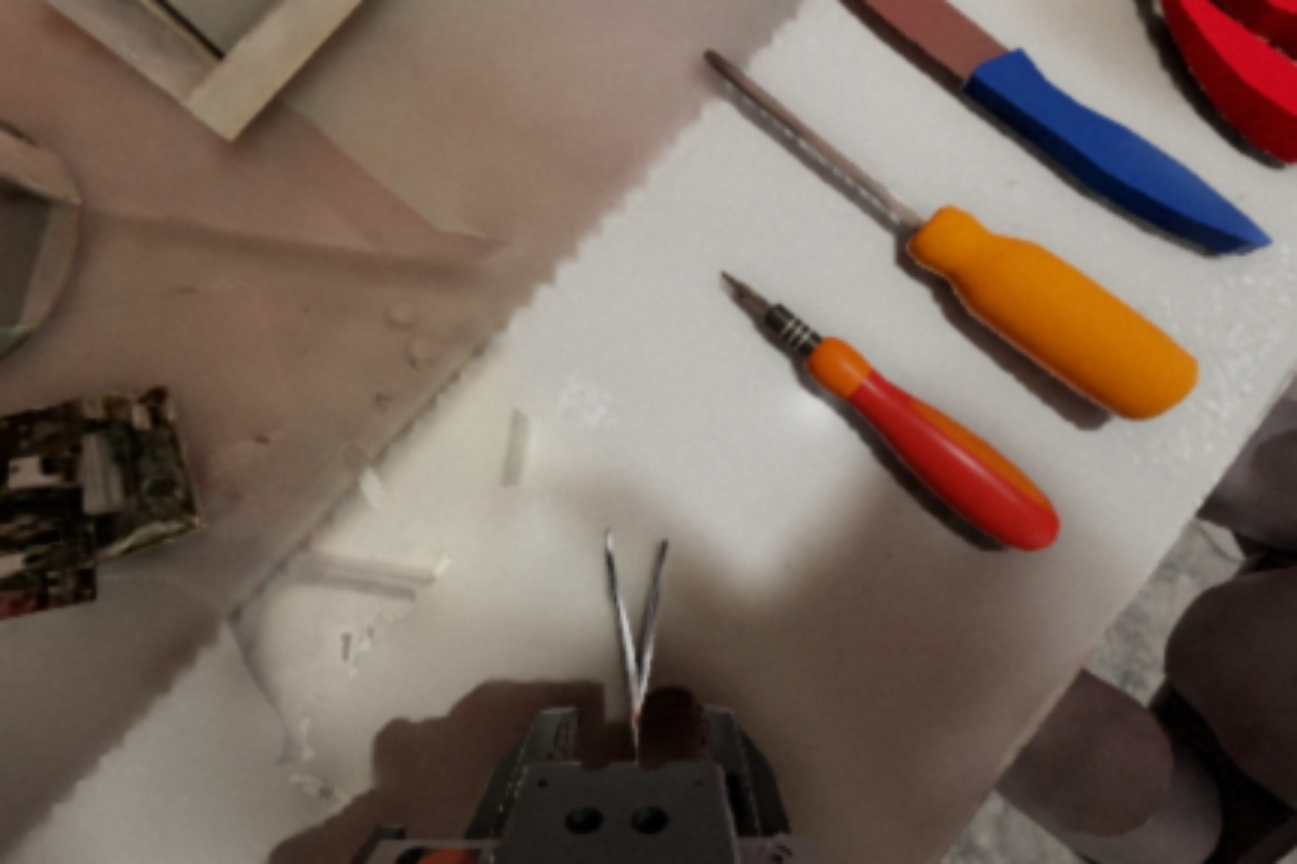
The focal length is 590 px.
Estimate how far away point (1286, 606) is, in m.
0.326
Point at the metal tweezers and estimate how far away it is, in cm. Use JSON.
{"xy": [615, 588], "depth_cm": 18.9}
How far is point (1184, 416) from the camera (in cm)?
20.5
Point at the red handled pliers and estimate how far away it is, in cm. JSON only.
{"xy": [1280, 100], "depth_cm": 20.3}
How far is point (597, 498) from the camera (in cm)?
20.0
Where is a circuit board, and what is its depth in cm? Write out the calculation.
Pixel: (79, 513)
Endpoints: (3, 415), (47, 610)
Apparent size = sqrt((47 - 3)^2 + (610 - 415)^2) = 200 px
True size: about 6.5 cm
Depth = focal length * true size / apparent size = 590 * 6.5 / 200 = 19.2 cm
